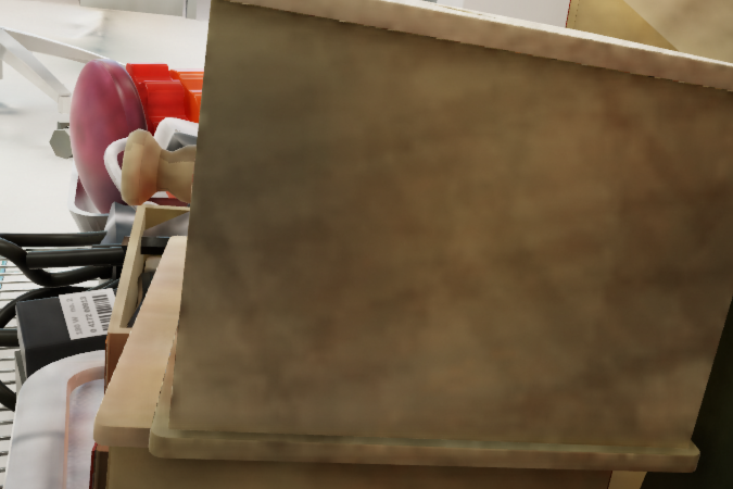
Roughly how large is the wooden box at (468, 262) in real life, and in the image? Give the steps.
Real span ≈ 17.4 cm
Opposite edges: (121, 196), (727, 312)
Span in pixels = sqrt((727 - 121)^2 + (312 - 196)^2) = 617 px
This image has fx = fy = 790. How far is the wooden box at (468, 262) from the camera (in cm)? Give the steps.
Depth = focal length * real span / span in pixels = 790 * 17.4 / 617 = 22.3 cm
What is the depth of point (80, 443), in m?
0.358
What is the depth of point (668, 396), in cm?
21.9
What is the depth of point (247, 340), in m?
0.186
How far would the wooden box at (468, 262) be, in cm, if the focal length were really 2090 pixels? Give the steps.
Depth = focal length * real span / span in pixels = 2090 * 17.4 / 617 = 58.9 cm
